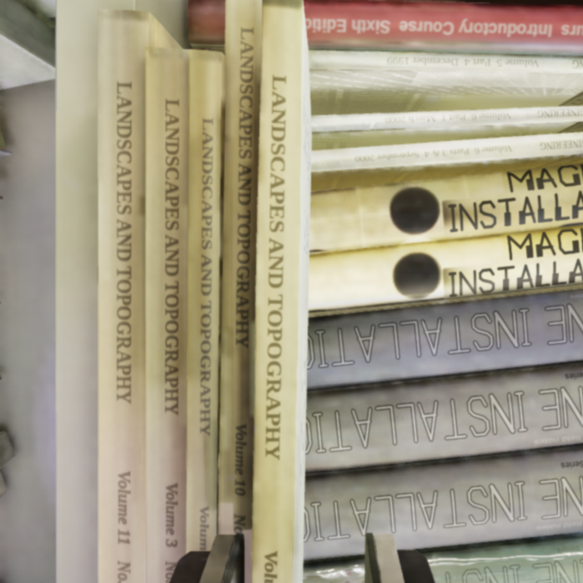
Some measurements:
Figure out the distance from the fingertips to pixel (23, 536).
17.1 in

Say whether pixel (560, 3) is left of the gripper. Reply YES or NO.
NO

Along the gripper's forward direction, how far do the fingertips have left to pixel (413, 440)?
7.4 in

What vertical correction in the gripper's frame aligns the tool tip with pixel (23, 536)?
Down by 5.1 in

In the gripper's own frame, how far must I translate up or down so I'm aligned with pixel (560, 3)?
Up by 7.1 in

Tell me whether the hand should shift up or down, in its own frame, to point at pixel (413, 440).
Down

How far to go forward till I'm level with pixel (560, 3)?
5.9 in

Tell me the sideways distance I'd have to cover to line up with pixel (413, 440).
Right by 1.9 in

